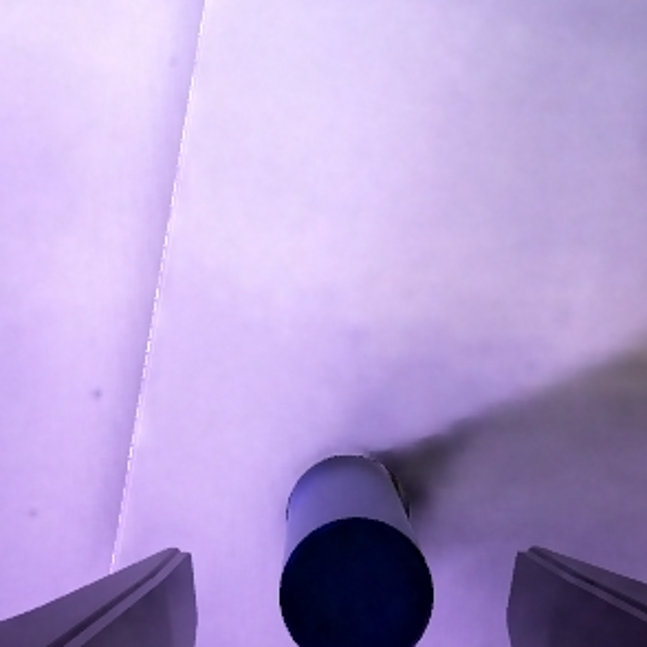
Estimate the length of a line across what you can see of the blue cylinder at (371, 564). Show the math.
True span ≈ 1.5 cm
Edge pixels: (281, 564), (426, 564)
Span in pixels = 426 − 281 = 145 px
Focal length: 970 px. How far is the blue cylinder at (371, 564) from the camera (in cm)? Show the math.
Distance from the camera = focal length × true span / span in pixels = 970 × 1.5 / 145 = 10.0 cm
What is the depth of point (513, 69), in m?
0.137
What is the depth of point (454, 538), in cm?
13.4
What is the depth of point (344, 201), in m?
0.136
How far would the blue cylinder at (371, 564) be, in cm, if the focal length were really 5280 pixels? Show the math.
Distance from the camera = focal length × true span / span in pixels = 5280 × 1.5 / 145 = 54.6 cm
